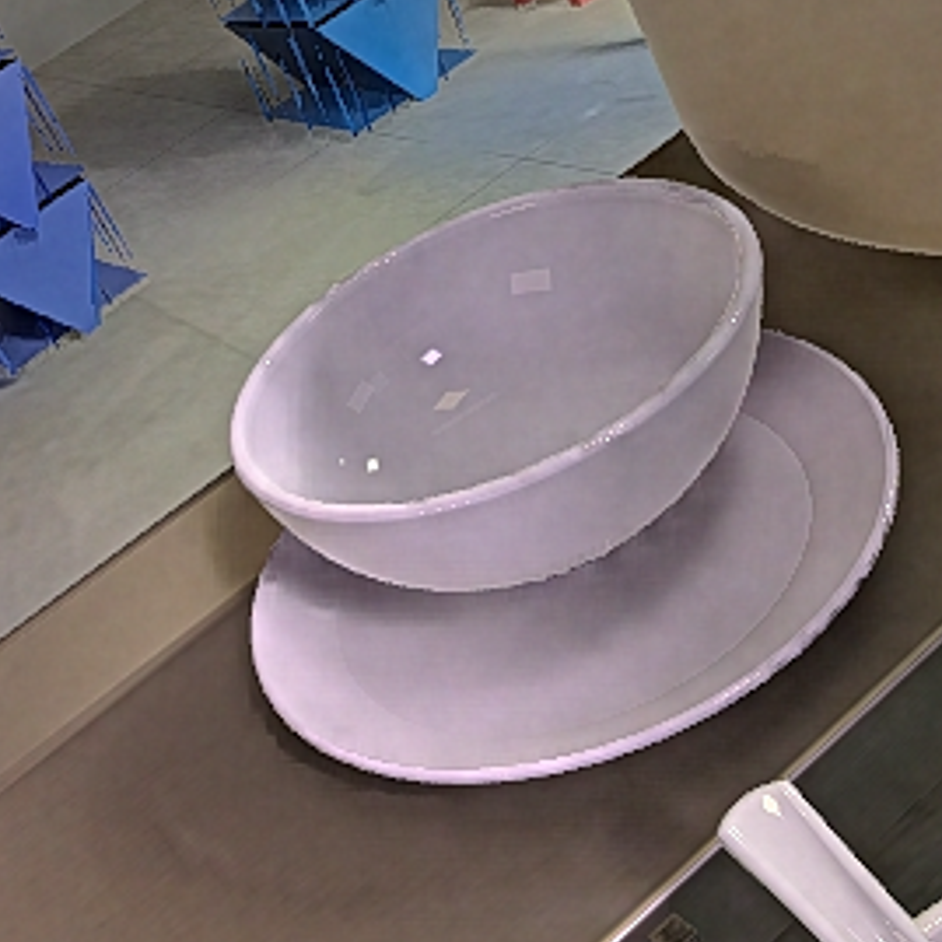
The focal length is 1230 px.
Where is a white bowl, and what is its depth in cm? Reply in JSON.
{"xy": [572, 432], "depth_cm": 29.3}
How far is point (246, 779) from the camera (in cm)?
27.2
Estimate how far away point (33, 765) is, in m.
0.307
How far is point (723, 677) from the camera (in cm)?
22.0
